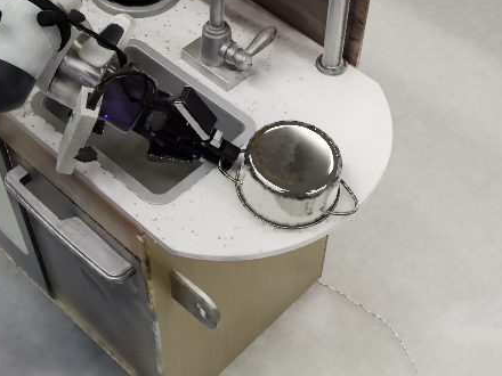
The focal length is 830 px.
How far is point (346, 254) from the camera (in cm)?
164.3
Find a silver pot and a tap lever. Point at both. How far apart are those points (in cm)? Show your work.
Silver pot: at (283, 178), depth ≈ 94.2 cm
Tap lever: at (237, 57), depth ≈ 108.4 cm
Offset across the image ≈ 17.0 cm
Depth offset = 108.4 - 94.2 = 14.2 cm
Total distance = √(offset across the image² + depth offset²) = √(17.0² + 14.2²) = 22.2 cm
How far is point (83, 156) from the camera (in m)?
0.902
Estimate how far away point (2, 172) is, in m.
1.227
